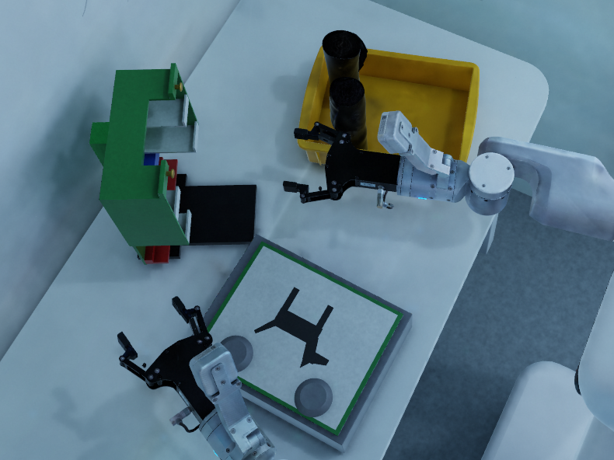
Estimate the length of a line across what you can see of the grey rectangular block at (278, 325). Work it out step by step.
Actual size ≈ 22.1 cm
Edges: (226, 297), (370, 375)
Size in the image = √((370 - 226)² + (375 - 297)²) = 164 px
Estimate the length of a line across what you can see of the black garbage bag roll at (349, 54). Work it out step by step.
Actual size ≈ 6.2 cm
Edges: (324, 59), (367, 51)
Size in the image = √((367 - 324)² + (59 - 51)²) = 44 px
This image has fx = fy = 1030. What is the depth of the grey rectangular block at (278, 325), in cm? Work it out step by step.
Distance = focal length · actual size / size in the image = 1030 · 22.1 / 164 = 138.8 cm
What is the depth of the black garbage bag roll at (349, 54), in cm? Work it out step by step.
Distance = focal length · actual size / size in the image = 1030 · 6.2 / 44 = 145.1 cm
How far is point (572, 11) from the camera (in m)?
1.677
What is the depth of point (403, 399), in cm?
137.4
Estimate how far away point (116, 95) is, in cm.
129.2
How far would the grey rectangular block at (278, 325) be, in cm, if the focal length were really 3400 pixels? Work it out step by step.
Distance = focal length · actual size / size in the image = 3400 · 22.1 / 164 = 458.2 cm
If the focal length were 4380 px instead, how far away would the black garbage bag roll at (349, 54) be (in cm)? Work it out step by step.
Distance = focal length · actual size / size in the image = 4380 · 6.2 / 44 = 617.2 cm
